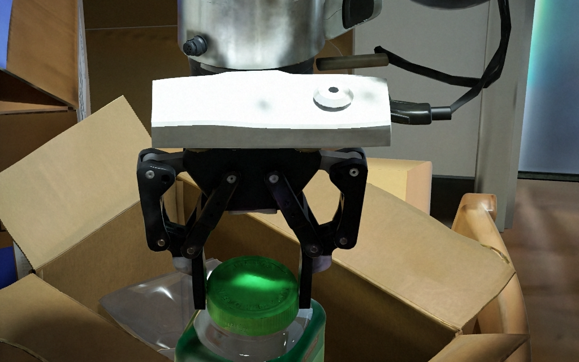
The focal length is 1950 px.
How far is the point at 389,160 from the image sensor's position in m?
2.072

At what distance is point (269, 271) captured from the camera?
1232mm

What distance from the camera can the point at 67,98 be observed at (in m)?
1.711

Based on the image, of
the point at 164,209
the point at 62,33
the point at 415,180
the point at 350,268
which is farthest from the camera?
the point at 415,180

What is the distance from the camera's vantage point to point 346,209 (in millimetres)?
1191

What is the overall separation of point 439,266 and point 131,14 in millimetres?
1261

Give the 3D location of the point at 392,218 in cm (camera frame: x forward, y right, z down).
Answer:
(162.6, 8.6, 3.1)

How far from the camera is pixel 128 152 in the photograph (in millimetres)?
1661

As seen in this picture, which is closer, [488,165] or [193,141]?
[193,141]

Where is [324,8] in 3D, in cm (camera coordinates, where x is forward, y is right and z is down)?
(113.4, 2.0, -10.1)

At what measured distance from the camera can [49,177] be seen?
162.2cm

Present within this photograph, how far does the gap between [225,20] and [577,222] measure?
2.121 m

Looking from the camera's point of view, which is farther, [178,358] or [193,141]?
[178,358]

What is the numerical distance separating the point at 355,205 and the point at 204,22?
0.519 feet

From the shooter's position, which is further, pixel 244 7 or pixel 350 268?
pixel 350 268

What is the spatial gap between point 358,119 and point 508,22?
0.132m

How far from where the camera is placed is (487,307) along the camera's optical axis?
1798 millimetres

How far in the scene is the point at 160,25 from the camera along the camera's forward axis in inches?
108.97

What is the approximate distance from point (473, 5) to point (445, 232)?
559mm

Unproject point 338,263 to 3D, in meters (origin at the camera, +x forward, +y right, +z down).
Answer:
(1.596, 0.041, 0.067)

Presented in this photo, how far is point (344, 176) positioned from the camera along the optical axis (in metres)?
1.182

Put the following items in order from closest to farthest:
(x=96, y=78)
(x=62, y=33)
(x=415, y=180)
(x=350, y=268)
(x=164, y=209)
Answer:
1. (x=164, y=209)
2. (x=350, y=268)
3. (x=62, y=33)
4. (x=415, y=180)
5. (x=96, y=78)

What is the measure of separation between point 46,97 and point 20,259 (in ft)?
0.593
